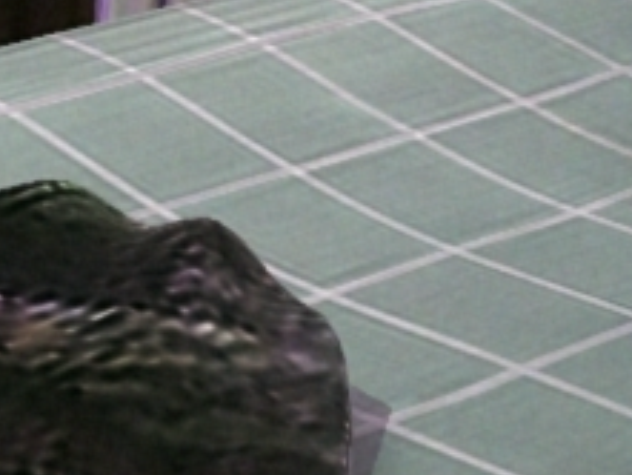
estimated depth of the point at x=613, y=181 = 0.67m
farther one between the black crumpled bag at x=141, y=367 and the point at x=267, y=47 = the point at x=267, y=47
the point at x=72, y=353 range from camera = 0.49m
